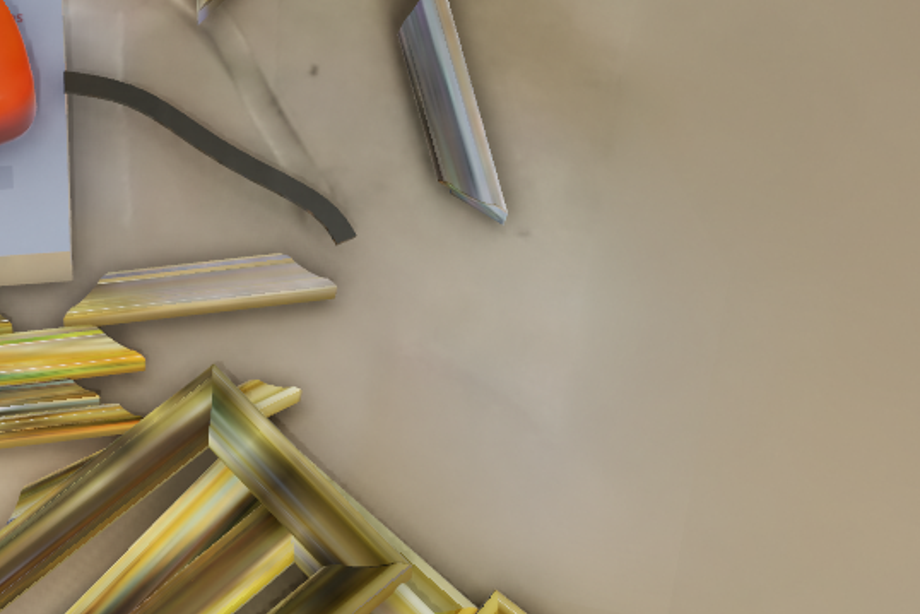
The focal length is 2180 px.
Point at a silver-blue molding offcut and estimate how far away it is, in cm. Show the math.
Position in the image: (438, 57)
Edge pixels: (419, 112), (475, 96)
Size in pixels = sqrt((475 - 419)^2 + (112 - 96)^2) = 58 px
Physical size ≈ 2.4 cm
Depth = focal length * physical size / size in pixels = 2180 * 2.4 / 58 = 90.2 cm
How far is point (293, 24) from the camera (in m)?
0.926
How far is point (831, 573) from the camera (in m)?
0.866
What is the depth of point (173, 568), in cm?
84.0
